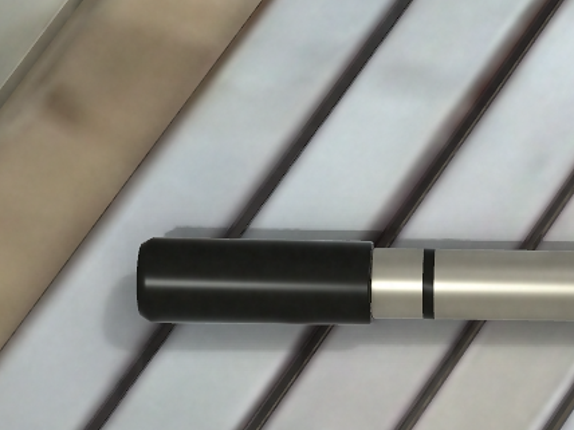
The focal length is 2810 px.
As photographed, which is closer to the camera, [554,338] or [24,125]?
[554,338]

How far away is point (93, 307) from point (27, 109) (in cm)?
4.6

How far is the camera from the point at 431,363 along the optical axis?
49.6 cm

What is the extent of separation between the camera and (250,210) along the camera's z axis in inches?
20.21

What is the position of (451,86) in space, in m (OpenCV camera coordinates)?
(0.030, -0.024, 0.517)

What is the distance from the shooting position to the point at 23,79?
0.533 m

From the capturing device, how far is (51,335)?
50.5 centimetres

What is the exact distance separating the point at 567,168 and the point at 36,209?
9.8 cm

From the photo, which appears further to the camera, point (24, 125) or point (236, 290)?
point (24, 125)

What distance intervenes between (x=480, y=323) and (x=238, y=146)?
0.182 feet

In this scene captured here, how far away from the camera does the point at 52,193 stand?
523 mm

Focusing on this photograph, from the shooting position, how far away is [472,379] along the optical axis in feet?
1.620

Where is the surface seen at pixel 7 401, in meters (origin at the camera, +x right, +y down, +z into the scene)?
(-0.050, 0.033, 0.500)

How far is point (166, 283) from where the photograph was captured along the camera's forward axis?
0.491 meters

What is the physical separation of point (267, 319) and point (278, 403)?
15mm

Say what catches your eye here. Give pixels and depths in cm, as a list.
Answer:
- marker pen (415, 276): 48.8 cm
- marker cap (284, 296): 48.9 cm

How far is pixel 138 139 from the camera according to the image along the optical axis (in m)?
0.525
